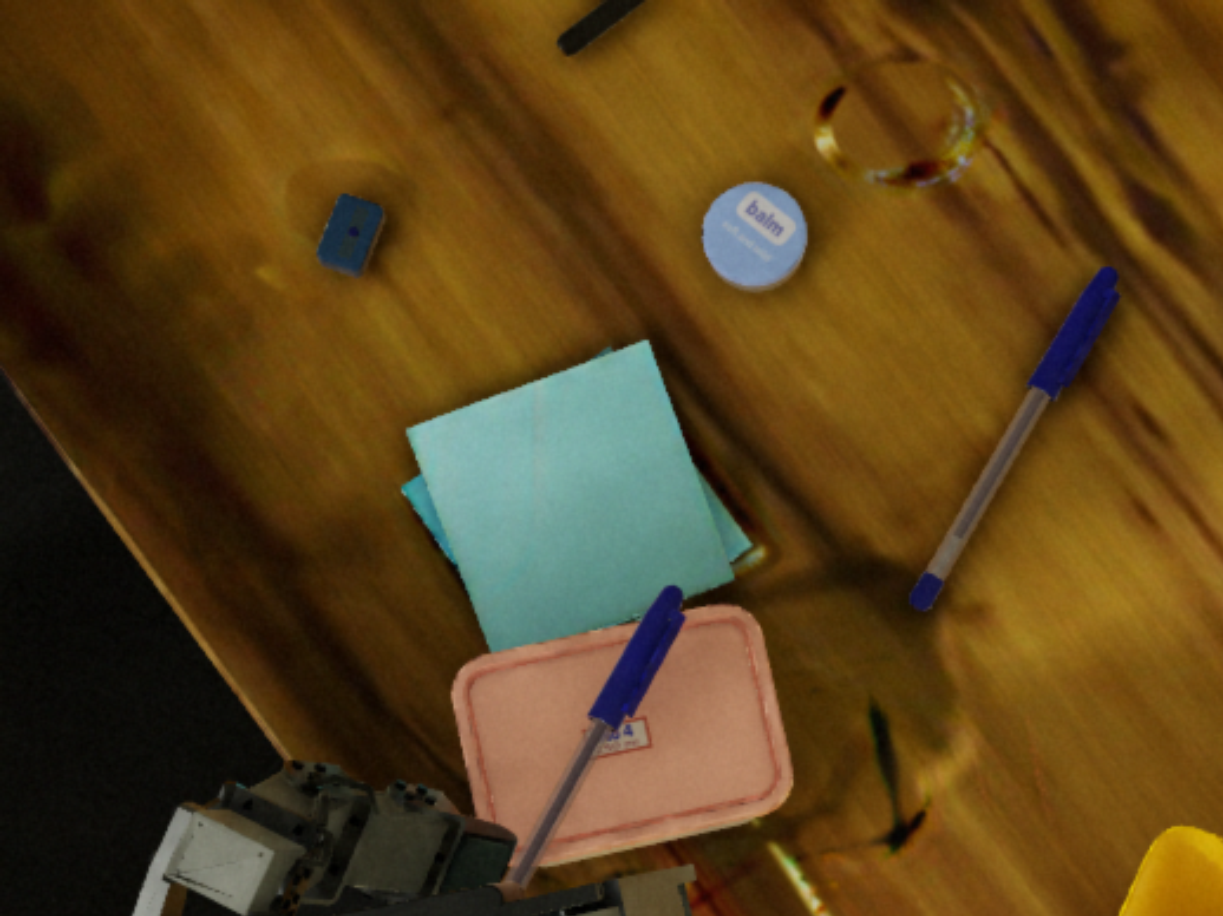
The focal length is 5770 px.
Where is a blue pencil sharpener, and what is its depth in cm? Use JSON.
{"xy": [345, 256], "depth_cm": 210.6}
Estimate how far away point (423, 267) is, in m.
2.118
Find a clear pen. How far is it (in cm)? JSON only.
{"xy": [539, 834], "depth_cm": 194.2}
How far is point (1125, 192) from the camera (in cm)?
212.6
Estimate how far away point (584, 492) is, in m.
2.087
